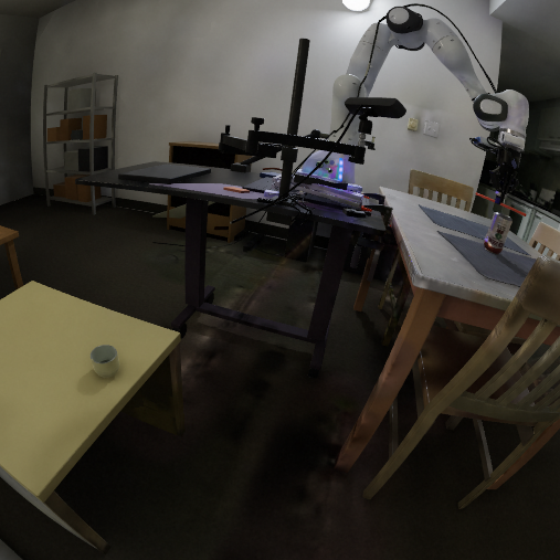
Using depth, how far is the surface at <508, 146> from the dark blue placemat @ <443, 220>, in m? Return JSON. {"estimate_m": 0.424}
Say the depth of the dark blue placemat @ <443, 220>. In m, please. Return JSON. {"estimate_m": 1.062}
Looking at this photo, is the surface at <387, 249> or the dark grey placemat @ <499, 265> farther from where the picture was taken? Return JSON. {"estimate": "surface at <387, 249>"}
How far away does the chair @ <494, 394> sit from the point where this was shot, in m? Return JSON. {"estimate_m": 0.676}
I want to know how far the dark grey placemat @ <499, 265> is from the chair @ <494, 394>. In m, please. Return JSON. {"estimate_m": 0.355}
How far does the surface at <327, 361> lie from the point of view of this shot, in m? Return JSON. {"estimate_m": 1.413}
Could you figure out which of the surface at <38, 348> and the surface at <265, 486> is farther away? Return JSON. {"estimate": "surface at <265, 486>"}
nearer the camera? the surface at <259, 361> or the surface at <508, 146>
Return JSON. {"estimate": "surface at <508, 146>"}
